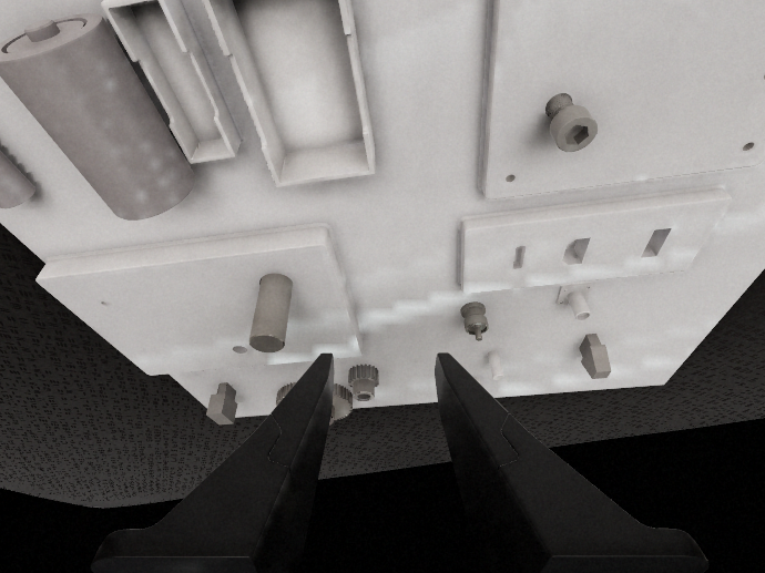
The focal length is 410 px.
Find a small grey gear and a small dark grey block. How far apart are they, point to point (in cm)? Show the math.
Small grey gear: at (365, 380), depth ≈ 29.9 cm
Small dark grey block: at (591, 354), depth ≈ 26.9 cm
Difference in the image plane ≈ 14.9 cm
Depth difference = 29.9 − 26.9 = 3.0 cm
Total distance = √(difference in the image plane² + depth difference²) = √(14.9² + 3.0²) = 15.2 cm
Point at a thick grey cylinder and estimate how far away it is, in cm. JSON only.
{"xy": [68, 60], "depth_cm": 11.3}
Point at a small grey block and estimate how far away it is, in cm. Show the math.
Location: (221, 407)
Edge pixels: (218, 424), (227, 382)
Size in pixels = √((227 − 218)² + (424 − 382)²) = 43 px
Actual size ≈ 3.2 cm
Distance = focal length × actual size / size in pixels = 410 × 3.2 / 43 = 30.5 cm
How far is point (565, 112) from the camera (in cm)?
13.5
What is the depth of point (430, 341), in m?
0.28
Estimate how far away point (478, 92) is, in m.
0.15
